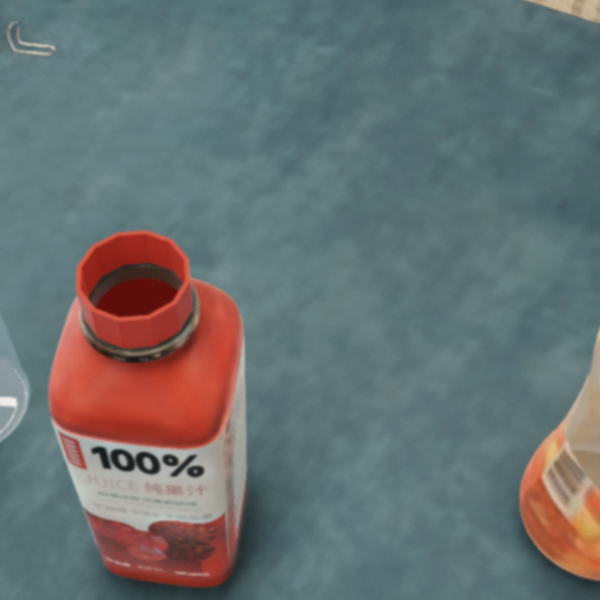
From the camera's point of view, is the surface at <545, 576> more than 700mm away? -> no
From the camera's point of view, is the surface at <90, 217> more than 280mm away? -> yes
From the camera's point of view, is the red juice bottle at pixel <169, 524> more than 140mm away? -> yes
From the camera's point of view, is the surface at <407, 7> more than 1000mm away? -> no
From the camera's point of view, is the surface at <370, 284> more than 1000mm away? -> no
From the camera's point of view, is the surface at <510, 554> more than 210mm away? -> yes
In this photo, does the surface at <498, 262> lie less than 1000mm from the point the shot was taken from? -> yes
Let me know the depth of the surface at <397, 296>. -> 501mm
